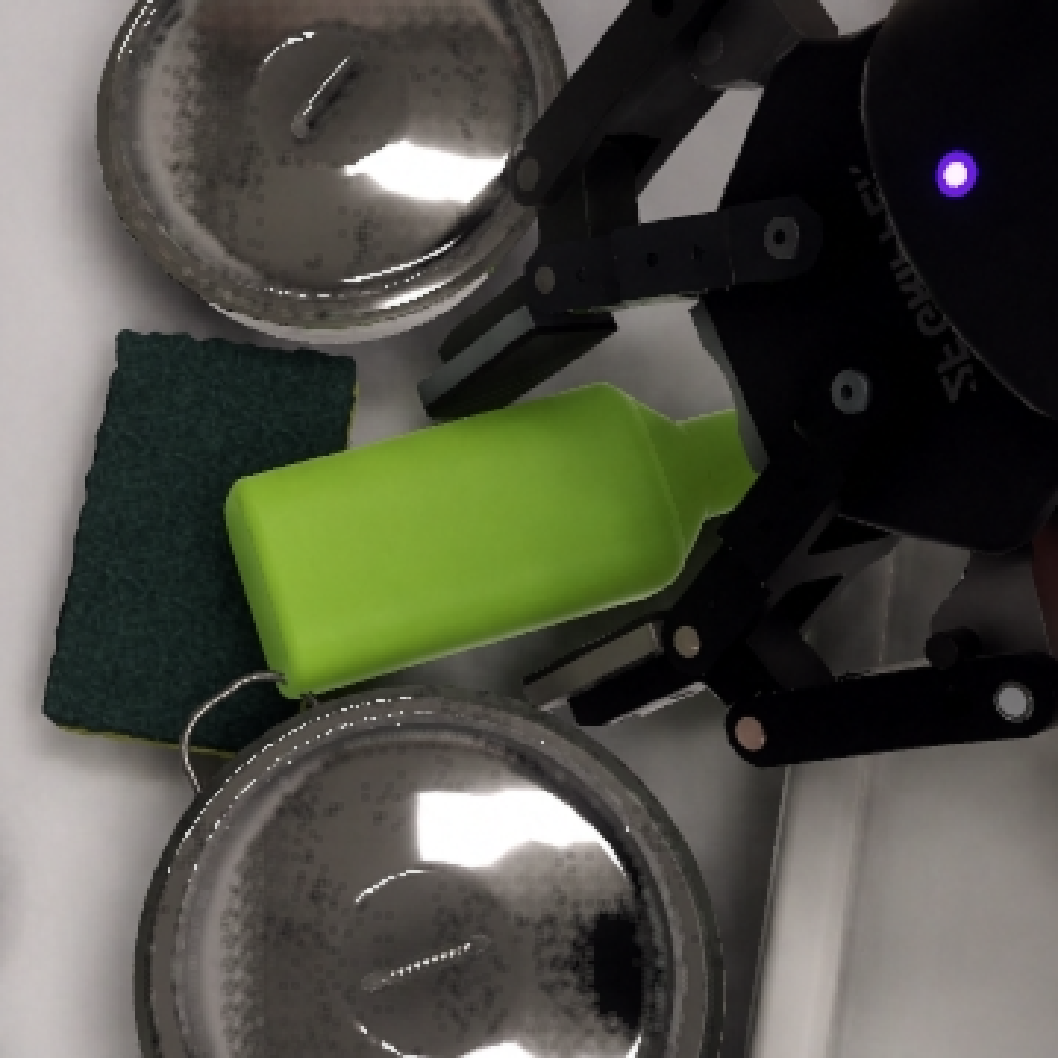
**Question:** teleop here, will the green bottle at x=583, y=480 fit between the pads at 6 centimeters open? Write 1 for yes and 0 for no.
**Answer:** 1

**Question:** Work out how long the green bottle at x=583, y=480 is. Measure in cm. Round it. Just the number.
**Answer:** 9

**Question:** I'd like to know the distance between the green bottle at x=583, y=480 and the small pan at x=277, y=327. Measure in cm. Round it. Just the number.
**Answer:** 8

